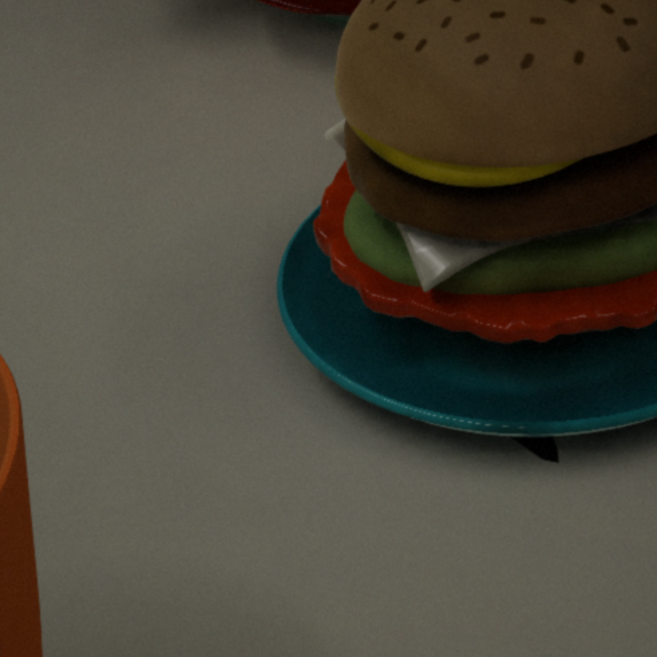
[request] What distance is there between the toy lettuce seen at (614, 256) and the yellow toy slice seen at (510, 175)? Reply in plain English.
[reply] The distance of the toy lettuce seen at (614, 256) from the yellow toy slice seen at (510, 175) is about 1 in.
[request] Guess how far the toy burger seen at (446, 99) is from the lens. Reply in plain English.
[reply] In this image, the depth of the toy burger seen at (446, 99) is roughly 11 in.
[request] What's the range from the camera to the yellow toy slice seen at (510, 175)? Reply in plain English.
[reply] The picture puts the yellow toy slice seen at (510, 175) at a depth of 11 in.
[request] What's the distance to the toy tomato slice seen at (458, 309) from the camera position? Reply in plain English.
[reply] The toy tomato slice seen at (458, 309) lies at roughly 12 in from the camera.
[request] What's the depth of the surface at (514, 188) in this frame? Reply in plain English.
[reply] The camera is separated from the surface at (514, 188) by 12 in.
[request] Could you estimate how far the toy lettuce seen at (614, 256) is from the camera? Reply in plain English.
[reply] The camera's distance to the toy lettuce seen at (614, 256) comes out to 12 in.
